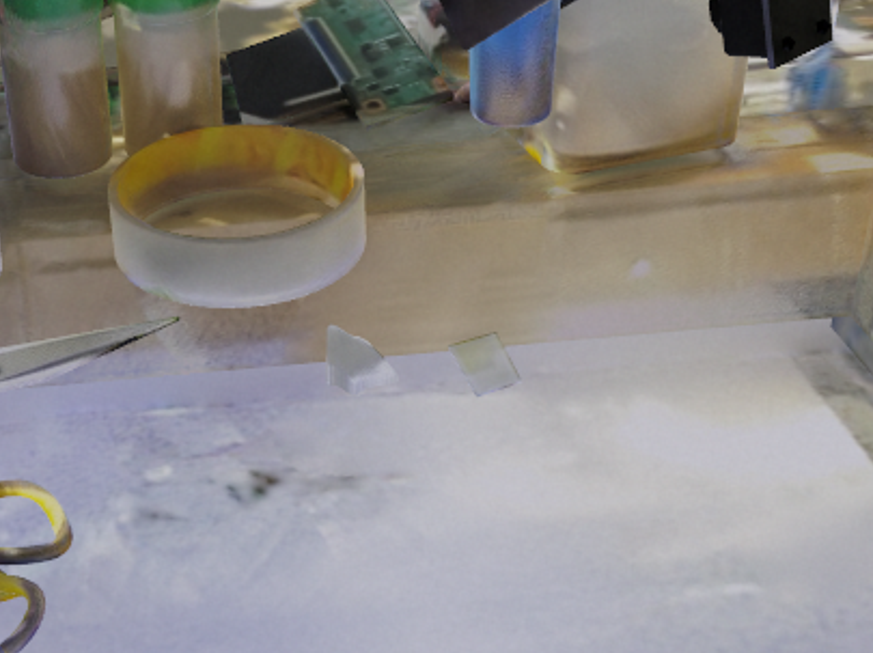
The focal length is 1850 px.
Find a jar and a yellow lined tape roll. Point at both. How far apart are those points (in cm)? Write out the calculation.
Jar: at (26, 16), depth ≈ 61.7 cm
Yellow lined tape roll: at (298, 272), depth ≈ 58.9 cm
Difference in the image plane ≈ 12.6 cm
Depth difference = 61.7 - 58.9 = 2.8 cm
Total distance = √(difference in the image plane² + depth difference²) = √(12.6² + 2.8²) = 12.9 cm
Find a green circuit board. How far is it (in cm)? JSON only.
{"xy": [330, 42], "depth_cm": 70.9}
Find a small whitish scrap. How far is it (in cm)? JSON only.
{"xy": [345, 363], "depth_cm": 55.0}
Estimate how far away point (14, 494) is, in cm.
49.2
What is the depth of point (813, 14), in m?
0.507
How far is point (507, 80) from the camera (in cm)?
58.2
